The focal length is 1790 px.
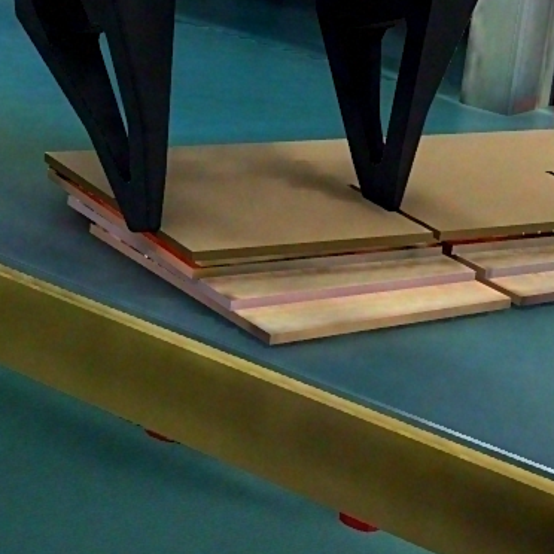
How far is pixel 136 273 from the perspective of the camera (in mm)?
527

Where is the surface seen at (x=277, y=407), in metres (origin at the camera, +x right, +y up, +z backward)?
(0.000, -0.034, -0.466)

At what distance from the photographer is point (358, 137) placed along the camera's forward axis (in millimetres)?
567

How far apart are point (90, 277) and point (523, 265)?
134mm

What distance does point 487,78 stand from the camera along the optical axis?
2.540ft

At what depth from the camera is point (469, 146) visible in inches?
25.39

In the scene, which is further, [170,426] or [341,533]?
[341,533]

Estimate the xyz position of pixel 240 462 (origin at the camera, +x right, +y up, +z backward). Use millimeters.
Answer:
(-10, -49, -478)

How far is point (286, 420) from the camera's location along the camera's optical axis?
1.527 ft

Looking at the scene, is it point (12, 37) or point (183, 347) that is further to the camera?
point (12, 37)

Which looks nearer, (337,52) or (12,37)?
(337,52)

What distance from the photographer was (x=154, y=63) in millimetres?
490

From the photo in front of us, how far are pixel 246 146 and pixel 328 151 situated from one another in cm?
2.9

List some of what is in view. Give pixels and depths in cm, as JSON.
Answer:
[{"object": "slotted strip", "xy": [243, 295], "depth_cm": 49.7}]

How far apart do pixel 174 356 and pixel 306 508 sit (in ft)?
5.92

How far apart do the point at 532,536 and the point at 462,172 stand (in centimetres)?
20.9

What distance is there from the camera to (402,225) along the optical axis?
543 mm

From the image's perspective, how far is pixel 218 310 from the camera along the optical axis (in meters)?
0.50
